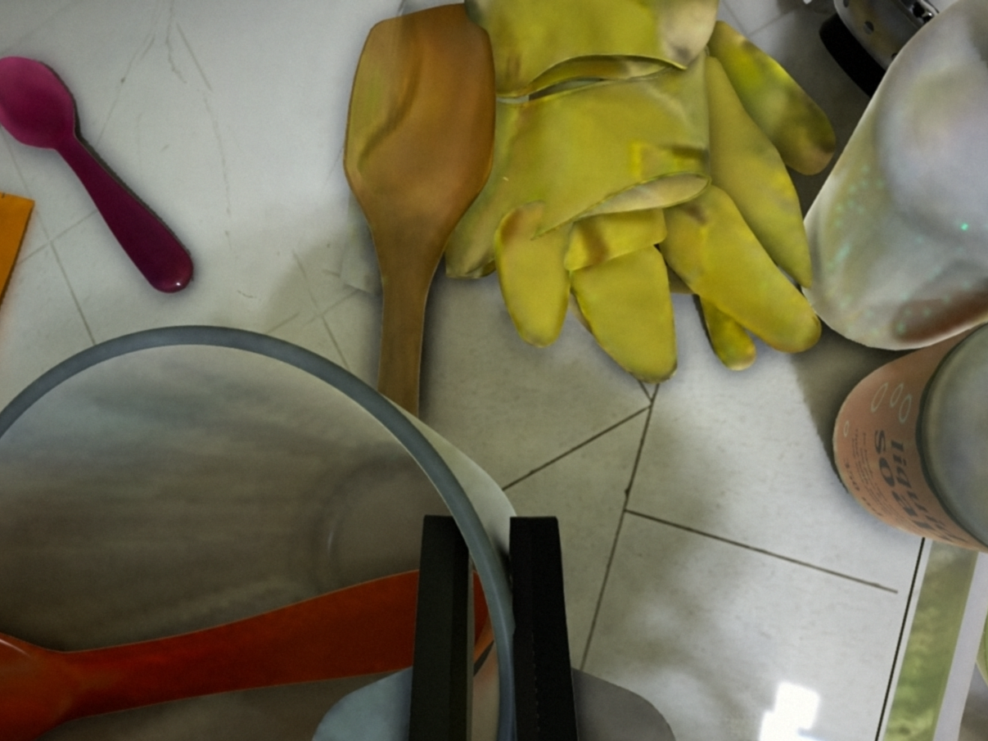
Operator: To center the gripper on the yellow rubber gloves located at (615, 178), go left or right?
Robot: right
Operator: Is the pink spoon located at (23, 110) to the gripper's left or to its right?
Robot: left
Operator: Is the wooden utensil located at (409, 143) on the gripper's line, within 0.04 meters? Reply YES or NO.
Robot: NO
